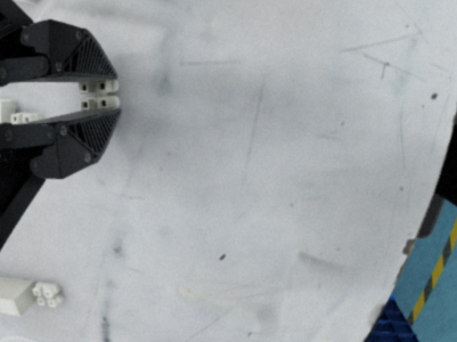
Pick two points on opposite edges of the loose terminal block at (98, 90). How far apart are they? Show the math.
True size ~ 1.7 cm
Opposite edges: (98, 80), (99, 109)
Size in the image = sqrt((99 - 98)**2 + (109 - 80)**2) = 29 px
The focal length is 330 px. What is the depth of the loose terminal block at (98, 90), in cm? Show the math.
Distance from the camera = focal length * true size / size in the image = 330 * 1.7 / 29 = 19.3 cm
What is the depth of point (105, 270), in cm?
23.4
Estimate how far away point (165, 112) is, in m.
0.21
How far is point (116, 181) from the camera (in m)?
0.22
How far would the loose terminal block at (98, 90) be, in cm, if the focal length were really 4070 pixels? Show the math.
Distance from the camera = focal length * true size / size in the image = 4070 * 1.7 / 29 = 238.6 cm
